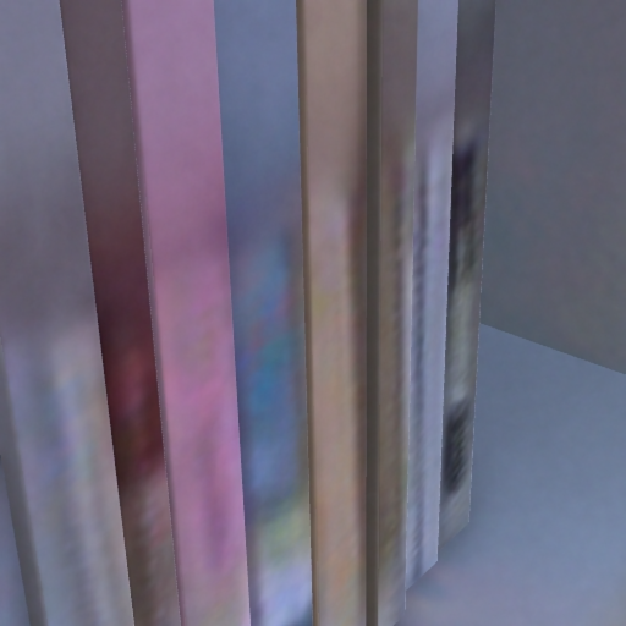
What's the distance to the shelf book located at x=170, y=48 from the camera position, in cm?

Its depth is about 22.7 centimetres.

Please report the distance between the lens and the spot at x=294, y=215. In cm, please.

The camera is 27.6 centimetres from the spot at x=294, y=215.

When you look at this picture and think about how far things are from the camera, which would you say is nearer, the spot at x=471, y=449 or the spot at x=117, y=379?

Closer: the spot at x=117, y=379

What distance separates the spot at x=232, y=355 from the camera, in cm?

It's roughly 26.9 centimetres from the lens.

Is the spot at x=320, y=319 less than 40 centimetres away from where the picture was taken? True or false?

True

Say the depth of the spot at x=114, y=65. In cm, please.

Roughly 21.8 centimetres.

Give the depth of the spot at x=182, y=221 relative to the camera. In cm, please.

Maybe 24.4 centimetres.

